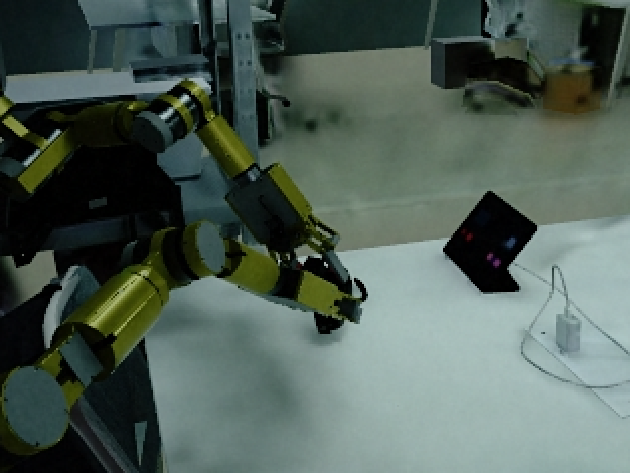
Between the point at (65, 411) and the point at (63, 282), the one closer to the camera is the point at (65, 411).
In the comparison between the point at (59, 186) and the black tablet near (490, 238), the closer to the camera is the black tablet near (490, 238).
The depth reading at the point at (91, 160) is 215 cm.
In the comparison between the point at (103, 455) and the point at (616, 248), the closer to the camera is the point at (103, 455).
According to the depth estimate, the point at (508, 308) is 155 cm from the camera.
